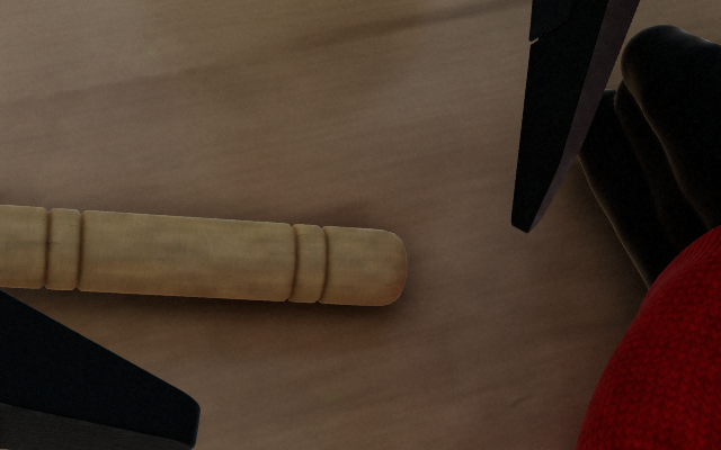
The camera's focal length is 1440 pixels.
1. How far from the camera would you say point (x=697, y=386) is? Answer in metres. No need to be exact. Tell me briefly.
It's roughly 0.25 m from the lens.
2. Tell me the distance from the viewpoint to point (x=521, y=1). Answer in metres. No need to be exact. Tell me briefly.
Roughly 0.37 m.
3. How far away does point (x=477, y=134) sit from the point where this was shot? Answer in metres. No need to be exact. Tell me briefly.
I'd estimate 0.35 m.
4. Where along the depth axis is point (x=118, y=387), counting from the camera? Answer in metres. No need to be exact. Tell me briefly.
About 0.10 m.
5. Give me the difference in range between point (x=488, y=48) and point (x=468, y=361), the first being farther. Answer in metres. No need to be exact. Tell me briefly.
It's 0.05 m deeper.
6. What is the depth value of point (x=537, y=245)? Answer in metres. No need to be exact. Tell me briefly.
The camera is 0.33 m from point (x=537, y=245).
